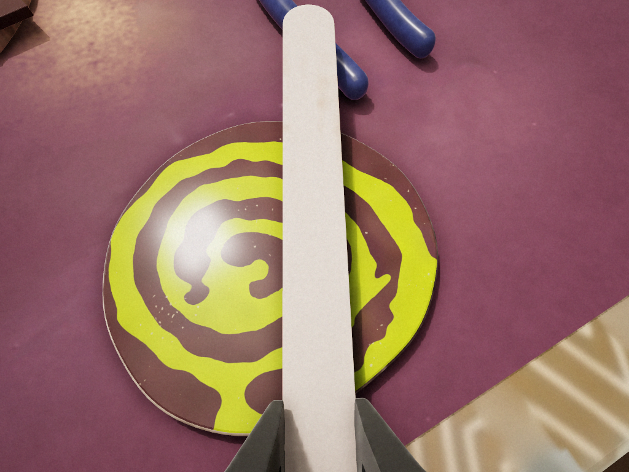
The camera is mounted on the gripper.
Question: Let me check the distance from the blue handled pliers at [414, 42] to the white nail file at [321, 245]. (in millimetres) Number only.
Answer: 107

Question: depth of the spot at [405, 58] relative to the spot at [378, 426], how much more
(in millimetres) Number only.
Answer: 97

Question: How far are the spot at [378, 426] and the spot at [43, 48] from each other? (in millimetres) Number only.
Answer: 210

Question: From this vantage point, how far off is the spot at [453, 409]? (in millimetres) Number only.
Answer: 128

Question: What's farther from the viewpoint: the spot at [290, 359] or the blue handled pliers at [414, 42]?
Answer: blue handled pliers at [414, 42]

